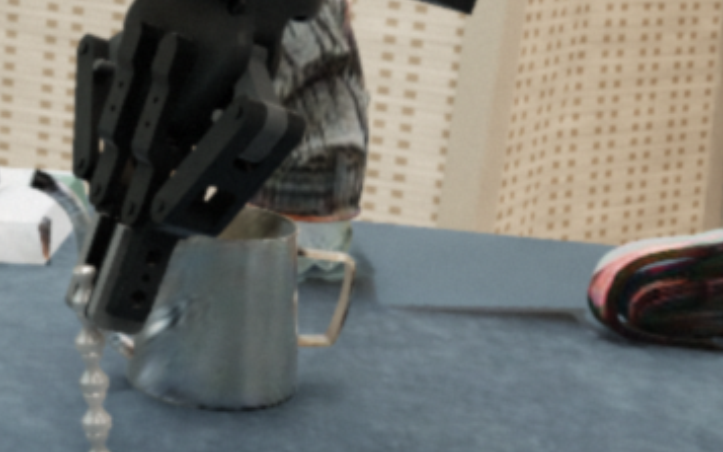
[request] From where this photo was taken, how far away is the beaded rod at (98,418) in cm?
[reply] 64.3
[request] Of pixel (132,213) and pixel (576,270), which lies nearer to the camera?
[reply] pixel (132,213)
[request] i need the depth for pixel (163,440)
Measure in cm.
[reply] 71.1
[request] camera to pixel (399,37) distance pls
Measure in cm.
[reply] 152.9
